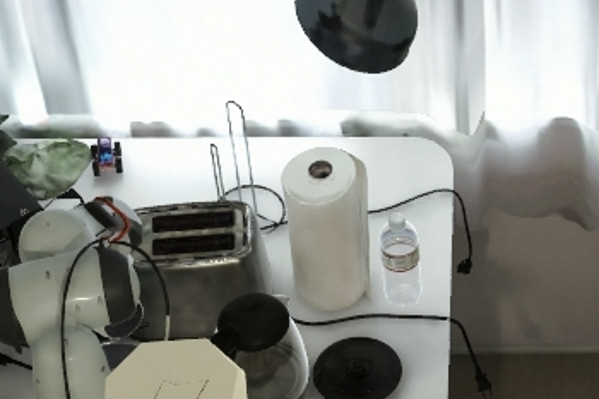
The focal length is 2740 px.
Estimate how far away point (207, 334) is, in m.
4.51
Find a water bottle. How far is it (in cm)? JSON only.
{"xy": [403, 242], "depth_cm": 445.2}
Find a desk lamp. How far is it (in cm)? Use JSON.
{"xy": [372, 19], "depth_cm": 421.7}
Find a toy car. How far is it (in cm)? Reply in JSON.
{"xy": [106, 160], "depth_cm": 476.5}
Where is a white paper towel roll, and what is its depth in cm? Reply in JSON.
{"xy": [312, 190], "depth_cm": 438.2}
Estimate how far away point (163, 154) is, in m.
4.82
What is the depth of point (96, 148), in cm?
480.6
